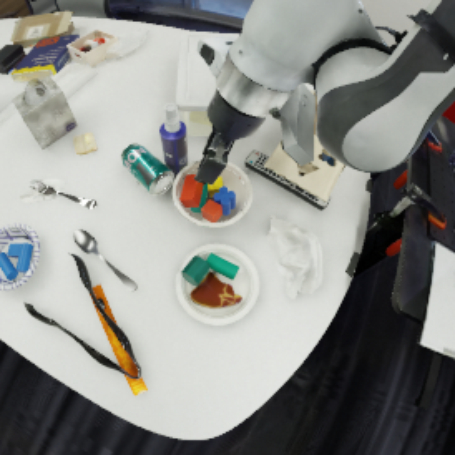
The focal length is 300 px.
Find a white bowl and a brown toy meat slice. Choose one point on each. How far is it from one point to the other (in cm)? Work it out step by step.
White bowl: pixel (243, 200), depth ≈ 57.3 cm
Brown toy meat slice: pixel (205, 293), depth ≈ 52.5 cm
Offset in the image plane ≈ 19.0 cm
Depth offset = 57.3 − 52.5 = 4.8 cm
Straight-line distance = √(offset in the image plane² + depth offset²) = √(19.0² + 4.8²) = 19.6 cm
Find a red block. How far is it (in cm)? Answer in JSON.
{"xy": [190, 196], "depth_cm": 55.0}
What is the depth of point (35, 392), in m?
1.116
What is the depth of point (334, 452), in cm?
98.9
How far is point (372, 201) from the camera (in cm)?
146.6
